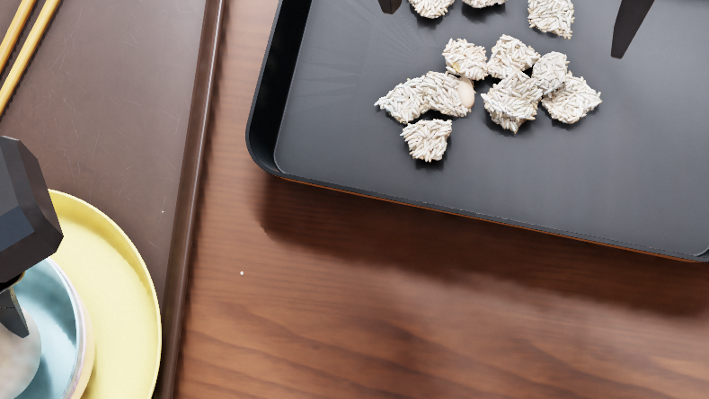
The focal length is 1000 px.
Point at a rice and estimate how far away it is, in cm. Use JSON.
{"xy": [465, 60], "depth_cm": 58.2}
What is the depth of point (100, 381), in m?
0.574
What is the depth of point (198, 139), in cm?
59.3
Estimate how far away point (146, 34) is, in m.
0.638
